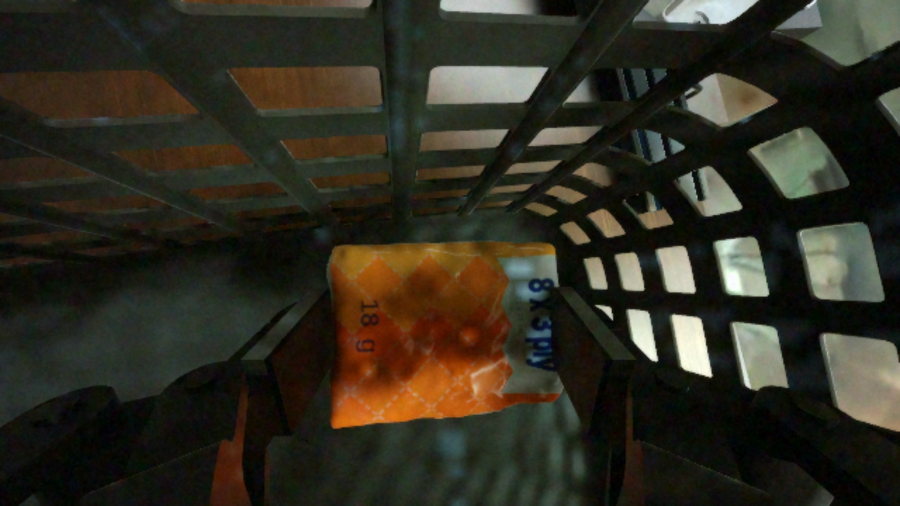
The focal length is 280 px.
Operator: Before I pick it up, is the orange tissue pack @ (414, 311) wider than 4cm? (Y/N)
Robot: Y
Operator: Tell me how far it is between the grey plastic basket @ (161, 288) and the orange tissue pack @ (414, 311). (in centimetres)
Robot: approximately 16cm
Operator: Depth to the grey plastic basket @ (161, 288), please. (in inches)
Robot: approximately 6in
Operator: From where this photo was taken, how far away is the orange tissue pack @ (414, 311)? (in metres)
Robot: approximately 0.08m
